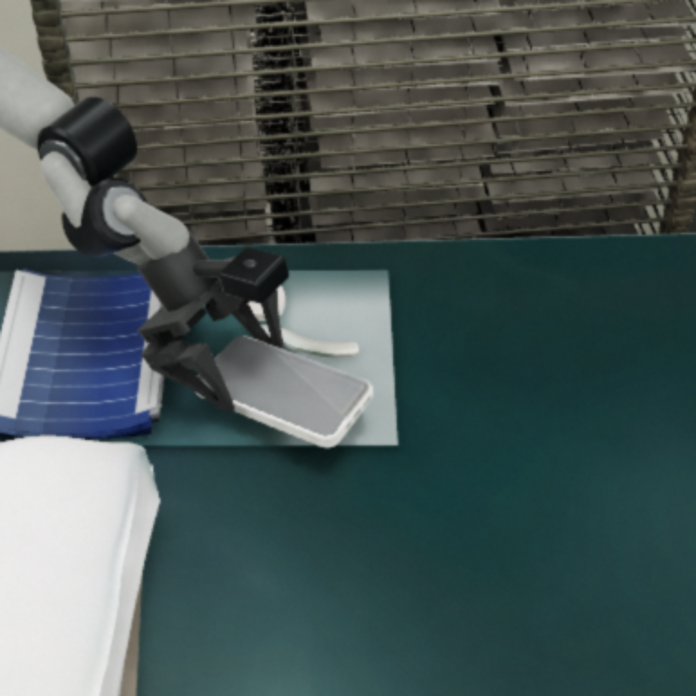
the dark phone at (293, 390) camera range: 1.072 metres
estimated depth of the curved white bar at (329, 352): 1.160 metres
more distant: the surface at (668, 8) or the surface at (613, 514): the surface at (668, 8)
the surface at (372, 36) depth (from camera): 1.188 metres
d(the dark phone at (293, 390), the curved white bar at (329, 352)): 0.099 metres
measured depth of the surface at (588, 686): 0.933 metres
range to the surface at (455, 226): 1.351 metres
